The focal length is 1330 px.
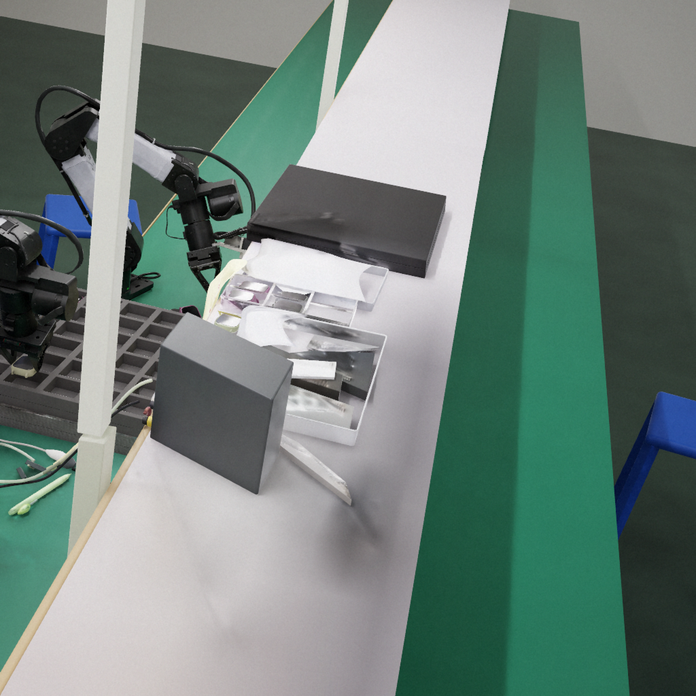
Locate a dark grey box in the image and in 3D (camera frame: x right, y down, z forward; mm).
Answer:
(198, 379), at (-200, 42, 1778)

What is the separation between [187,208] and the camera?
271.7 centimetres

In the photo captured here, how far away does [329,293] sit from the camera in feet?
7.689

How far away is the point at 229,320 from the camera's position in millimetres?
2211

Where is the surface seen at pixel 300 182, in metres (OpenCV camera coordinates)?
(-0.101, -0.350, 2.809)

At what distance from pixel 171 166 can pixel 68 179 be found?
0.213m

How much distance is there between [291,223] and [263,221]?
0.183 feet

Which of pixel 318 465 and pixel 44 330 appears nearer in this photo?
pixel 318 465

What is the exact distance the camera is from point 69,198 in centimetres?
407.4

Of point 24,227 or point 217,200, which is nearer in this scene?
point 24,227

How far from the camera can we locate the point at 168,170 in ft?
8.751

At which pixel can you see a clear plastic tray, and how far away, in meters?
(351, 335), 2.233 meters

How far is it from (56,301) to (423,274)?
73.4 cm

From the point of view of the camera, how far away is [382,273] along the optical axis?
98.81 inches

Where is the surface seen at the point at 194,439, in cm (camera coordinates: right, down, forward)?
(-21.0, 12.5, 181.6)

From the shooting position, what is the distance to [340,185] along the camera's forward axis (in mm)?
2829

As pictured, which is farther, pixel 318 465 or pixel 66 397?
pixel 66 397

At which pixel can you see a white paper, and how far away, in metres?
(306, 279), 2.372 metres

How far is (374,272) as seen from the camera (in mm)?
2512

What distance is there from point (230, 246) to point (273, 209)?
14.6cm

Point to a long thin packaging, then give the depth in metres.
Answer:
(288, 445), 1.889 metres
